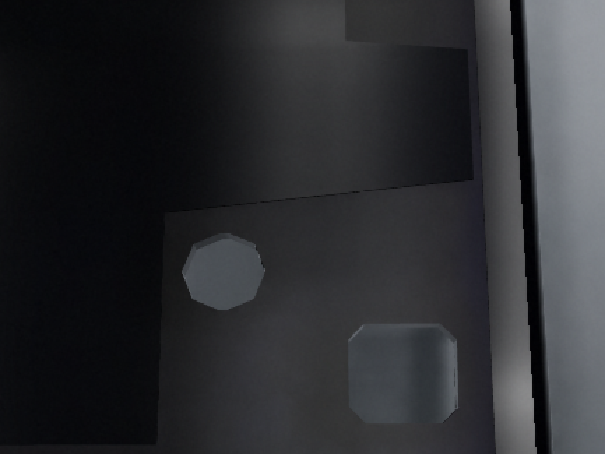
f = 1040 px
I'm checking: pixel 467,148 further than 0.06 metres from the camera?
yep

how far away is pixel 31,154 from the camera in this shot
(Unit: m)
about 0.097 metres

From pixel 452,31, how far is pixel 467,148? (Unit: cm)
about 1.2 centimetres

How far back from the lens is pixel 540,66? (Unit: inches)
about 8.5 inches

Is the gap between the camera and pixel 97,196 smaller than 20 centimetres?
yep

